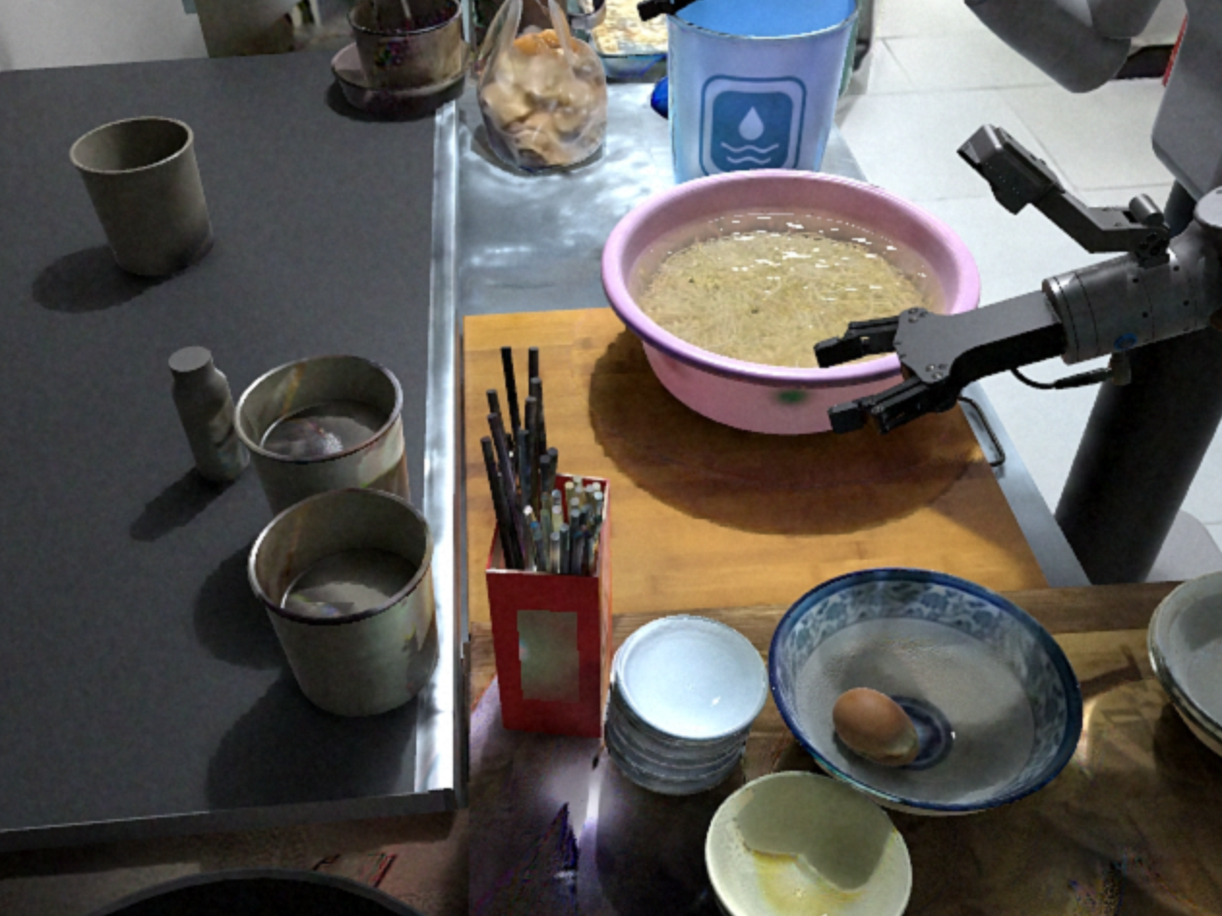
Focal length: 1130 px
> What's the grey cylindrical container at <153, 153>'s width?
0.110 m
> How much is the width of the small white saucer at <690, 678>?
0.097 m
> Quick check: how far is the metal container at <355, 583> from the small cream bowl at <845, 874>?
0.384 m
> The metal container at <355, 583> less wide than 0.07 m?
no
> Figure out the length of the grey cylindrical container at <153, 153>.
0.172 m
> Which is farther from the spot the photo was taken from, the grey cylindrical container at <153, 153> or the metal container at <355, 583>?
the grey cylindrical container
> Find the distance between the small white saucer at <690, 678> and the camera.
0.734 m
